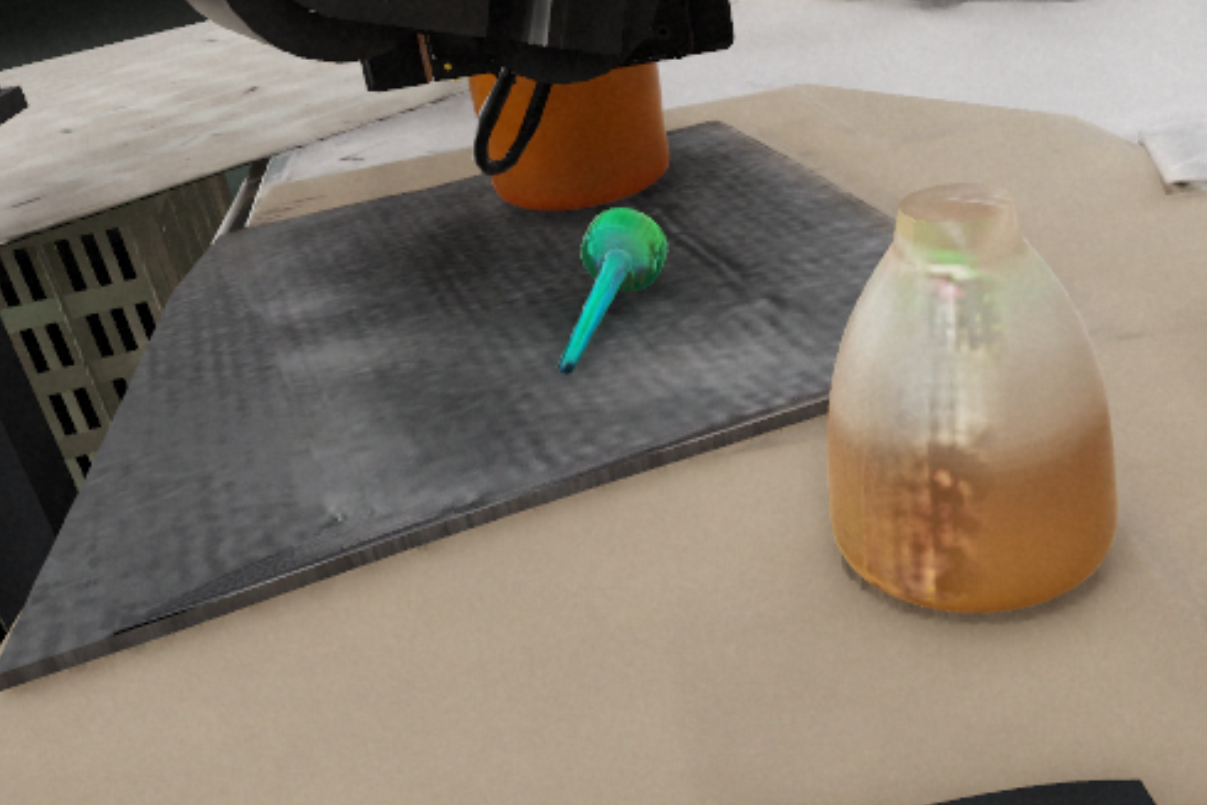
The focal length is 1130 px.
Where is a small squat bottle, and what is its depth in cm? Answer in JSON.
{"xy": [939, 371], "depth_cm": 23.5}
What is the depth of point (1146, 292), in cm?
38.8
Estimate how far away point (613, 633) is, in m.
0.266
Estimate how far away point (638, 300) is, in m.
0.429
